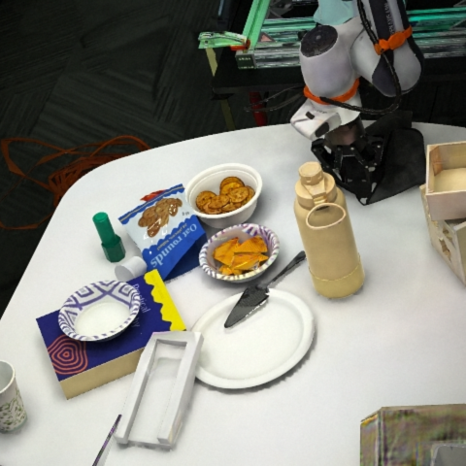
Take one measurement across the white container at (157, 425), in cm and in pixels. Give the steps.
Real size ≈ 10.5 cm
Opposite edges: (133, 379), (190, 397)
Size in the image = √((190 − 133)² + (397 − 379)²) = 60 px
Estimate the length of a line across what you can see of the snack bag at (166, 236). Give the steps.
Real size ≈ 12.6 cm
Opposite edges: (140, 251), (197, 219)
Size in the image = √((197 − 140)² + (251 − 219)²) = 65 px
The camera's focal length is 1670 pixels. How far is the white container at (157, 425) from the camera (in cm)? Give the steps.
Depth = focal length × real size / size in the image = 1670 × 10.5 / 60 = 292.2 cm
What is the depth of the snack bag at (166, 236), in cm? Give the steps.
Depth = focal length × real size / size in the image = 1670 × 12.6 / 65 = 323.7 cm
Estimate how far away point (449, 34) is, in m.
3.231
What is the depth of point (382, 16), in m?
2.827
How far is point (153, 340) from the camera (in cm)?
292.8
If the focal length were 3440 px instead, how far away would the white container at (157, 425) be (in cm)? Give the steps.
Depth = focal length × real size / size in the image = 3440 × 10.5 / 60 = 602.0 cm
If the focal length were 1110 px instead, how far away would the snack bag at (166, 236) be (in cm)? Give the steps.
Depth = focal length × real size / size in the image = 1110 × 12.6 / 65 = 215.2 cm
